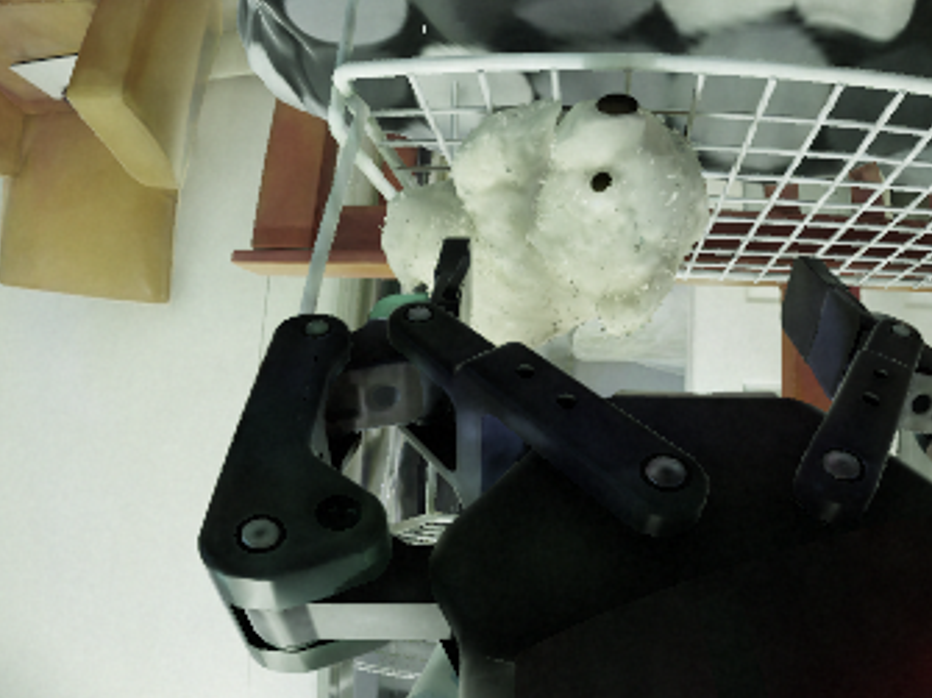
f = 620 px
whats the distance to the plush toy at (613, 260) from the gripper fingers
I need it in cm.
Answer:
2.8cm
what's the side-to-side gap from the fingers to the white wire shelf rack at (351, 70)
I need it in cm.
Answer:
9.5cm to the left
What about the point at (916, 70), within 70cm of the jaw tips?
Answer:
yes
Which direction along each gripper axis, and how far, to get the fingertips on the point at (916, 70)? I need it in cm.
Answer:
26.7cm to the right, 4.1cm up, 25.7cm forward
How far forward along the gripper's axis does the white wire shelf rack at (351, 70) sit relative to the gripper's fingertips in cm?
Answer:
8.2cm
